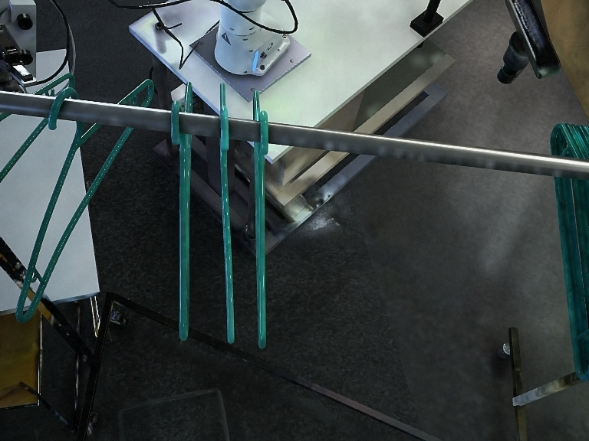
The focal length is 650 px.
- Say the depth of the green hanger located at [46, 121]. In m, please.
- Around 1.00 metres.
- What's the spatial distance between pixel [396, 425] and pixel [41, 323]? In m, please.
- approx 1.12 metres
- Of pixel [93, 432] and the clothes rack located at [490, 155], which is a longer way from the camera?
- Pixel [93, 432] is the farther one.
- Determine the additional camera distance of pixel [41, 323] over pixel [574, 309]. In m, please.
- Depth difference is 0.87 metres.
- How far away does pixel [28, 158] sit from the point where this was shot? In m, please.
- About 1.68 metres.
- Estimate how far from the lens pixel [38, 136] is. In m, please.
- Close to 1.71 metres.
